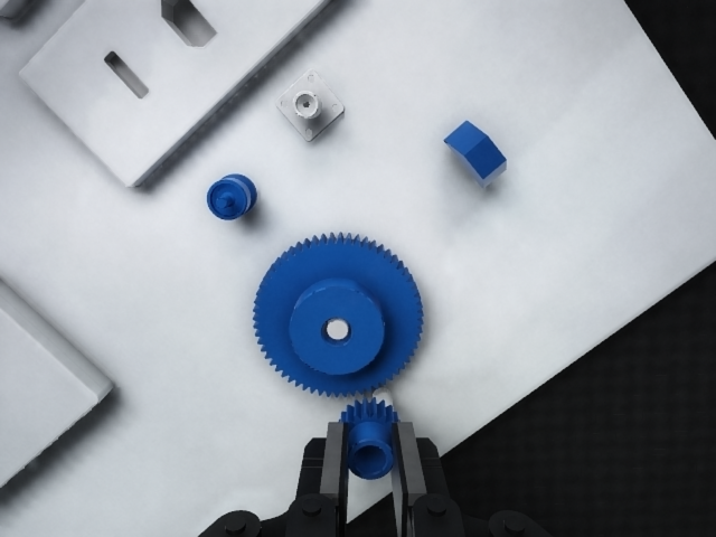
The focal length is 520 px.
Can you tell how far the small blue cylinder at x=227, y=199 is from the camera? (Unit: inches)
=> 6.6
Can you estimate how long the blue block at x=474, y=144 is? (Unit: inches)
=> 0.8
